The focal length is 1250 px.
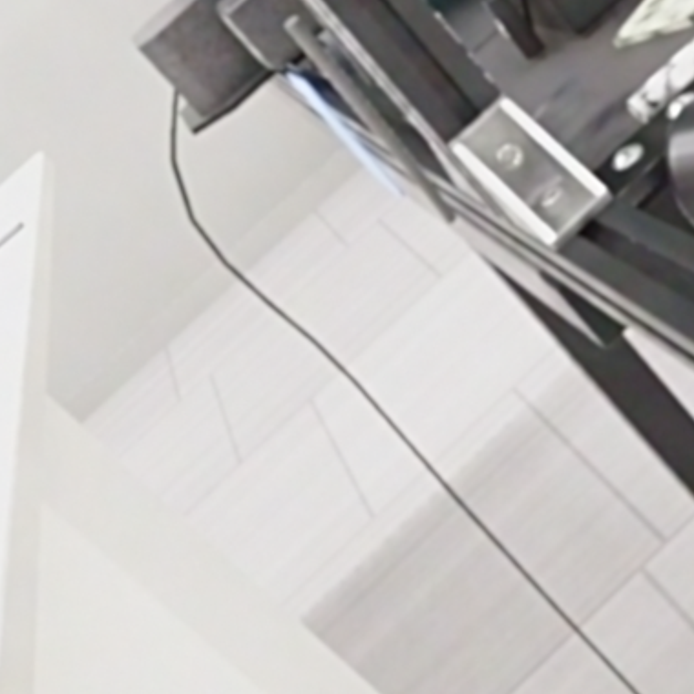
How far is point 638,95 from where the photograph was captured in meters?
0.343

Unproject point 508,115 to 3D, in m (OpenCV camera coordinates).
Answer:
(0.040, -0.058, 0.308)

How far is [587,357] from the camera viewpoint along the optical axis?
1.121m

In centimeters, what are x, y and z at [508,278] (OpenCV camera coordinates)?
(14.1, -6.0, 108.1)

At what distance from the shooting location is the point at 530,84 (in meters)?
0.451

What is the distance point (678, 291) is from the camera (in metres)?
0.257

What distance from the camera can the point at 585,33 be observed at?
450 millimetres

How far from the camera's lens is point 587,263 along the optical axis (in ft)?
0.918

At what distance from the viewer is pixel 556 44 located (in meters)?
0.463

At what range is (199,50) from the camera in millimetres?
579

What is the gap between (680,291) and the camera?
0.842ft
